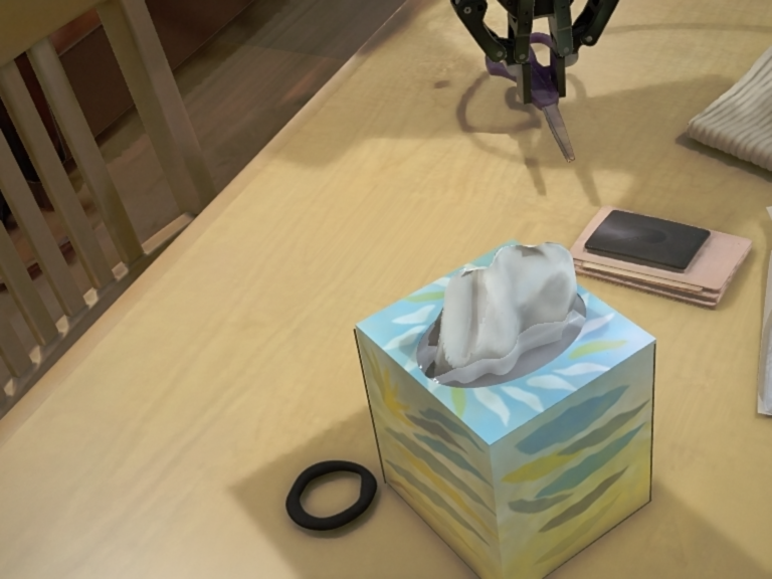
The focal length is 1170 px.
In the comparison between the card wallet and the white tissue located at 470,331, the closer to the camera is the white tissue.
The black hair tie sits 70 centimetres from the camera.
From where the picture was taken, the tissue box is about 59 centimetres away.
